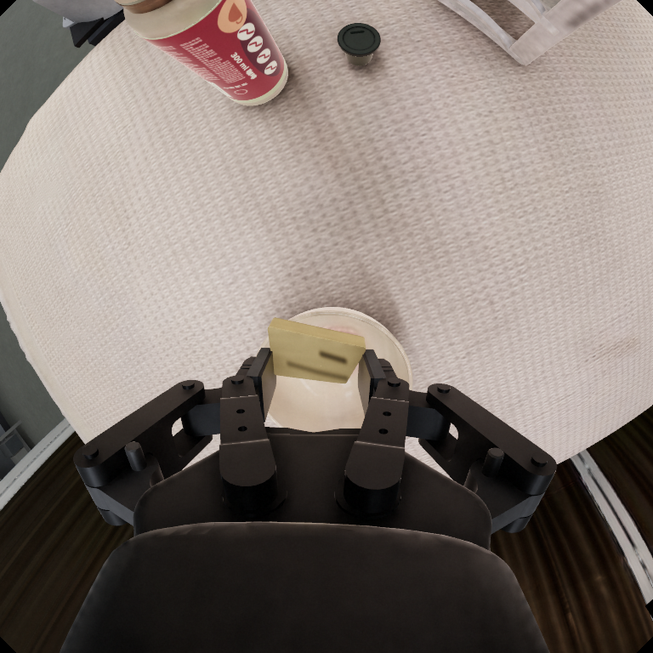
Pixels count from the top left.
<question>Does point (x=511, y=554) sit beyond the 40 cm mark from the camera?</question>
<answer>yes</answer>
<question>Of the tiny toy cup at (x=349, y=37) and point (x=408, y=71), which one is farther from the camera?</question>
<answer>point (x=408, y=71)</answer>
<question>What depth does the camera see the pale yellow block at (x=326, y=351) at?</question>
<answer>about 14.7 cm</answer>
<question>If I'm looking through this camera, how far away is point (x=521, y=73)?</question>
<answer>about 16.2 cm</answer>
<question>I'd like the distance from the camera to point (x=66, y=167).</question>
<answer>about 22.5 cm</answer>
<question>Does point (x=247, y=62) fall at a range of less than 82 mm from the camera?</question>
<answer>no</answer>
